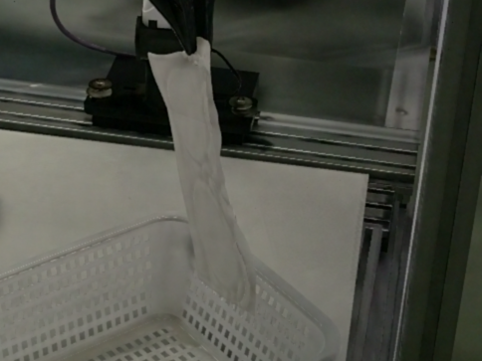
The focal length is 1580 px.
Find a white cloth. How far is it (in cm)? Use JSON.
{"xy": [217, 253], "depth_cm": 139.7}
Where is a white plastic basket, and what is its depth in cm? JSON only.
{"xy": [169, 254], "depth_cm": 155.3}
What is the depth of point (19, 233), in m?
1.694
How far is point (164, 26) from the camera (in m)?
1.762
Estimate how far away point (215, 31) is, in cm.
208.1
